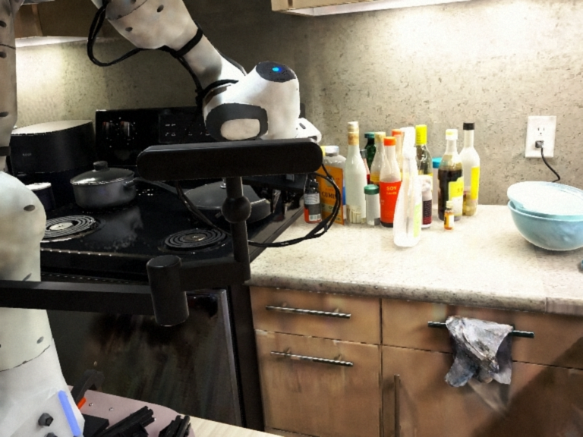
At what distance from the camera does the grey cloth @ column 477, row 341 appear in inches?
40.0 in.
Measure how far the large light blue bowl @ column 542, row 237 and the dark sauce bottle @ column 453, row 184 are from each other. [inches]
12.1 in.
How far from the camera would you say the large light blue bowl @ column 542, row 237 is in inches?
45.0 in.
